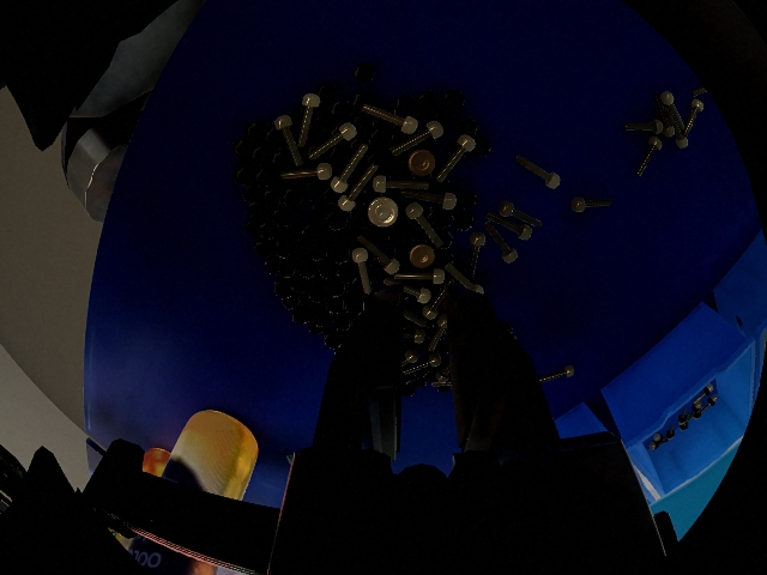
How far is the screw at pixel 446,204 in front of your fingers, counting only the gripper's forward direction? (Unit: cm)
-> 2.4 cm
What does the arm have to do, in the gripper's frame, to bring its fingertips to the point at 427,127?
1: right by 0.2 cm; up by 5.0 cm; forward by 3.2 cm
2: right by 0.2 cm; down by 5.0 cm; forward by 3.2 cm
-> 1: right by 0.2 cm; up by 5.0 cm; forward by 3.2 cm
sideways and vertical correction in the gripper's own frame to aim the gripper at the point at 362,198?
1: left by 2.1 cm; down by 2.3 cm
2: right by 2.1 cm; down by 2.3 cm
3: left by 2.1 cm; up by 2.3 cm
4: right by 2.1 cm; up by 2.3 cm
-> 3: left by 2.1 cm; up by 2.3 cm
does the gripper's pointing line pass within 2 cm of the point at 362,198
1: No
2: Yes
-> 1: No
